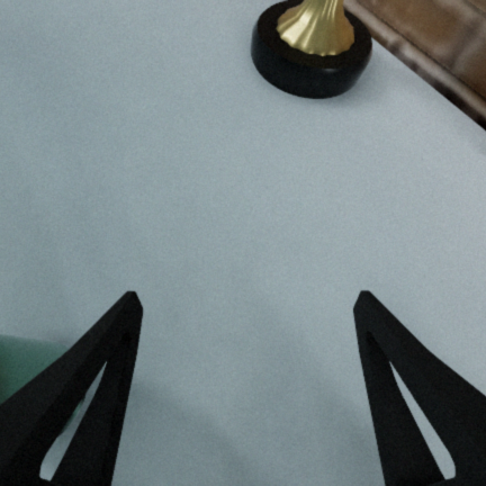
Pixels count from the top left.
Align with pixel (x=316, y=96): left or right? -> right
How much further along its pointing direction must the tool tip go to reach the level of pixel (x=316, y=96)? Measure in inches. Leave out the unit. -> 10.7
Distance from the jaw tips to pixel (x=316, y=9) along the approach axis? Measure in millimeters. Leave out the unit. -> 301
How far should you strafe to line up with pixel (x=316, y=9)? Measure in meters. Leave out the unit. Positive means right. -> +0.068
